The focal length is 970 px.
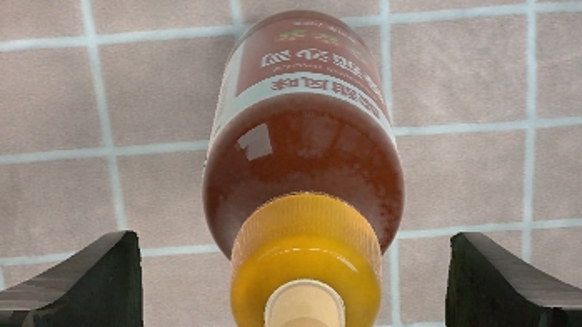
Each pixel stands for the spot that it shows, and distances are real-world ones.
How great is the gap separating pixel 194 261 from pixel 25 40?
96 millimetres

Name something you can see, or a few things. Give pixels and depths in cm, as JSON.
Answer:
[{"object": "reddish-brown bottle", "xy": [329, 97], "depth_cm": 23.1}]

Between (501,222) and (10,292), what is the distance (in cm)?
22.4

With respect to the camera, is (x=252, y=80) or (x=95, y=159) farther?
(x=95, y=159)

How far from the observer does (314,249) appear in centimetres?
18.5

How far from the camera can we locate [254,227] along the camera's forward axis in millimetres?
197

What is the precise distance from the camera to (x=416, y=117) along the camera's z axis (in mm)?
324

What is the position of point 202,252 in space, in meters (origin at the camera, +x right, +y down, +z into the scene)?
(-0.031, 0.032, 0.345)

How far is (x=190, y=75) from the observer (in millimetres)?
320

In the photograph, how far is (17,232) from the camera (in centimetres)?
34.3

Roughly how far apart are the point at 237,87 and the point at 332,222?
74 mm

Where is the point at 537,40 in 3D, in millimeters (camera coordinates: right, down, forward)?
(81, -40, 315)

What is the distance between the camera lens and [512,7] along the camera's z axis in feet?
1.020

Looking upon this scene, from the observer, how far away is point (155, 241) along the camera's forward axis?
34.3cm

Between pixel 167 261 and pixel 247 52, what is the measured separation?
0.099 meters

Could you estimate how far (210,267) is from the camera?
0.348 metres
